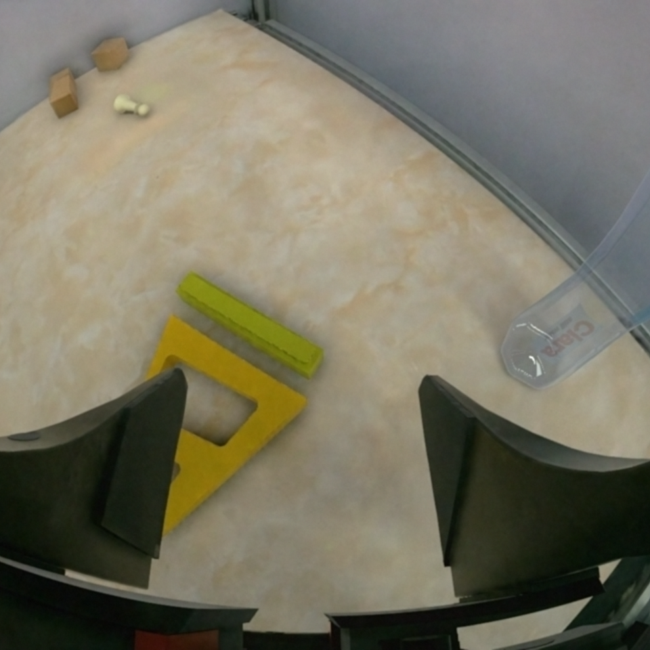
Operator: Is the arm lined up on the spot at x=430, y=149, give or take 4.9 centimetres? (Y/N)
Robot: N
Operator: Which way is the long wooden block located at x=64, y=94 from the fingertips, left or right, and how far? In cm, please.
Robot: My estimate is 27.5 centimetres left.
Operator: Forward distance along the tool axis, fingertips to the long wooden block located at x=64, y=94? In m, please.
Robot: About 0.317 metres.
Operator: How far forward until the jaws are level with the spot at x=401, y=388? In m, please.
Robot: 0.047 metres or so.
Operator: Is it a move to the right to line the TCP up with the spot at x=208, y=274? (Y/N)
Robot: N
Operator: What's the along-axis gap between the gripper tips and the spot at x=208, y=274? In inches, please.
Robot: Roughly 4.8 inches.
